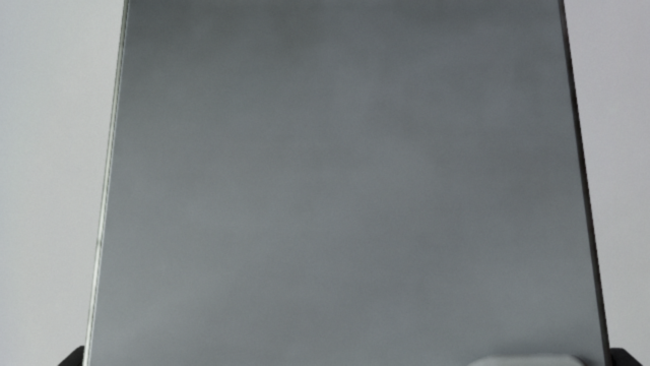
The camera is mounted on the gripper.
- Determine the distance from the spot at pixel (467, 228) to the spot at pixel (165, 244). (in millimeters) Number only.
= 43
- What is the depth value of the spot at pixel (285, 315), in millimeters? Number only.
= 91
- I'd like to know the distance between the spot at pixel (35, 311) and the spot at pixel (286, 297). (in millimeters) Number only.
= 811
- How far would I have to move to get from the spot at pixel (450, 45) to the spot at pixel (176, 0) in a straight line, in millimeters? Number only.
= 44
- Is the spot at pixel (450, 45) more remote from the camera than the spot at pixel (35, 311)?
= No.
